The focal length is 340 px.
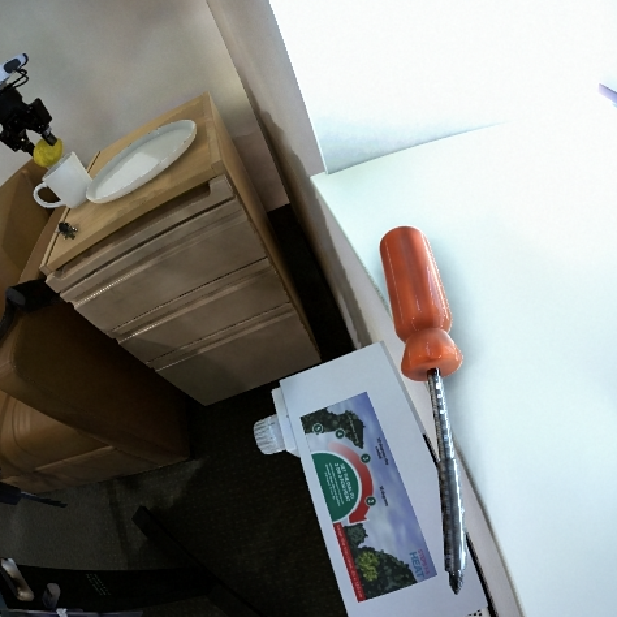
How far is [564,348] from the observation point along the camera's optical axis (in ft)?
0.490

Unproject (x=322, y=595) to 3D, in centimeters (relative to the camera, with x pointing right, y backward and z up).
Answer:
(4.2, -65.5, -73.8)

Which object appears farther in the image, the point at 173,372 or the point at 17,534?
the point at 17,534

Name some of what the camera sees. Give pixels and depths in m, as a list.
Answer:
- drawer (227, 365): 0.841 m
- yellow lemon (52, 152): 0.487 m
- black cloth (41, 297): 0.529 m
- screwdriver (411, 300): 0.159 m
- white mug (72, 181): 0.542 m
- white plate (139, 160): 0.592 m

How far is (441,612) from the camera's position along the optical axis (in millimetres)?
196

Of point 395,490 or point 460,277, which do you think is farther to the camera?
point 395,490

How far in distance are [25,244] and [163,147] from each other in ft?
2.057

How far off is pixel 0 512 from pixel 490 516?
6.925 feet

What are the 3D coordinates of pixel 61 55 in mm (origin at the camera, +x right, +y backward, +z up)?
(-770, -658, 814)

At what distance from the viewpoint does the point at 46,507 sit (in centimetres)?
97.7

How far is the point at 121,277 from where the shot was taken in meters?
0.549

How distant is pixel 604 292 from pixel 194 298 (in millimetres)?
632

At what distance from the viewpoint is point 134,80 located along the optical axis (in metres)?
0.829

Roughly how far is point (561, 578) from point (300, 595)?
2.843 ft

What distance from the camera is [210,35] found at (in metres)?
0.802

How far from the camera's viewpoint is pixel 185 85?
906 mm

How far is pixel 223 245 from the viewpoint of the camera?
566mm
